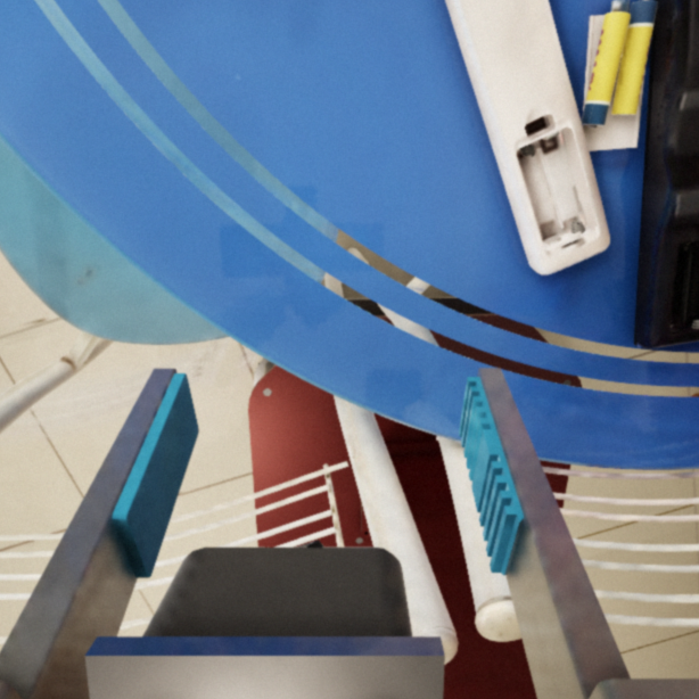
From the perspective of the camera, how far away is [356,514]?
0.876 m

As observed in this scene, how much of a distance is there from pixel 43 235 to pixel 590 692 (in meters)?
0.591

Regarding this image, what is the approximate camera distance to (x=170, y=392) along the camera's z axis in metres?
0.135

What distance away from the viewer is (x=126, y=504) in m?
0.107

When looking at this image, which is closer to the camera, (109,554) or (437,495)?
(109,554)

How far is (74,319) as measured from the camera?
0.571 meters

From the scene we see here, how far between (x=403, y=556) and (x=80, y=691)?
0.191 m

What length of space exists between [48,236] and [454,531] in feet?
1.841

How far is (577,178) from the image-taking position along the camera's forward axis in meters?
0.248

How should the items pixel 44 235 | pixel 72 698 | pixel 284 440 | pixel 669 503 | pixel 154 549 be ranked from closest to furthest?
pixel 72 698
pixel 154 549
pixel 669 503
pixel 44 235
pixel 284 440

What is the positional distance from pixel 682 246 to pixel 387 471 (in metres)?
0.196

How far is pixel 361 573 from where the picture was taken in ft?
0.173

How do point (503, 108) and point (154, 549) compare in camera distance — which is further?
point (503, 108)

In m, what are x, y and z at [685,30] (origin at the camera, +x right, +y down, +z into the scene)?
(0.139, -0.131, 0.221)

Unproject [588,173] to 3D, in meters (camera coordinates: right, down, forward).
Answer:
(0.107, -0.079, 0.241)

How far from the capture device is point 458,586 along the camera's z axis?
0.580 m

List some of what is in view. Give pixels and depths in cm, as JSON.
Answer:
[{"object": "white remote", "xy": [548, 172], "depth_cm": 24.7}, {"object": "yellow battery", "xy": [597, 87], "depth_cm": 23.4}]

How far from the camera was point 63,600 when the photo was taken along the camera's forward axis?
90 mm
